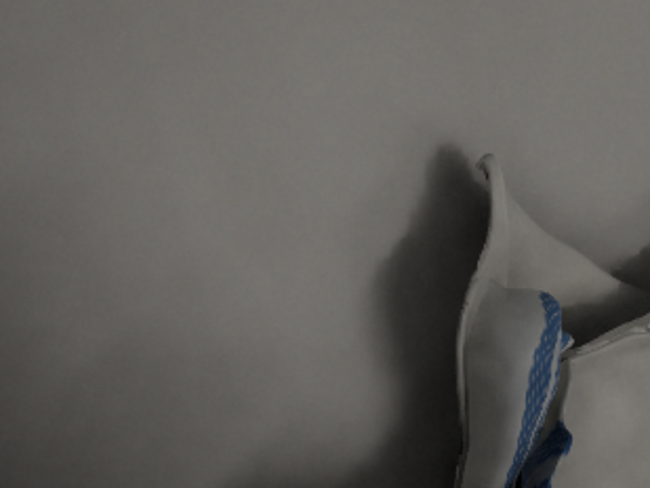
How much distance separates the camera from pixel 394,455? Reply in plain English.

Around 0.156m.

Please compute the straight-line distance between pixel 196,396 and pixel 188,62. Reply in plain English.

Around 0.051m.

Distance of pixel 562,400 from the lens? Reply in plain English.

I'd say 0.148m.

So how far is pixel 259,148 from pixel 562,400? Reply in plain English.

Estimated: 0.068m.

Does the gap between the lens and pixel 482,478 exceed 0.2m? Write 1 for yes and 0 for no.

0

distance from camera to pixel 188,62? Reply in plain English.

0.131m, roughly.

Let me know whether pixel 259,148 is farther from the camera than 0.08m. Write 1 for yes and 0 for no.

1

